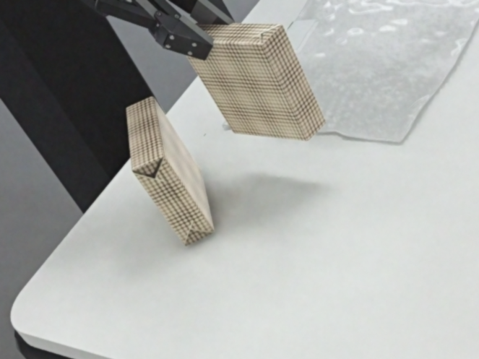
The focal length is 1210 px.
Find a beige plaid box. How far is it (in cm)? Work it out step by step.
Pixel: (282, 94)
Edges: (227, 25), (278, 137)
Size in pixels = sqrt((278 - 227)**2 + (137 - 25)**2) = 123 px
Real size ~ 11.0 cm
Depth = focal length * real size / size in pixels = 1210 * 11.0 / 123 = 108.2 cm
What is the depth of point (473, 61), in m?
1.132
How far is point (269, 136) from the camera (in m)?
1.079
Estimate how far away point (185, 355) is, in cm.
100.8
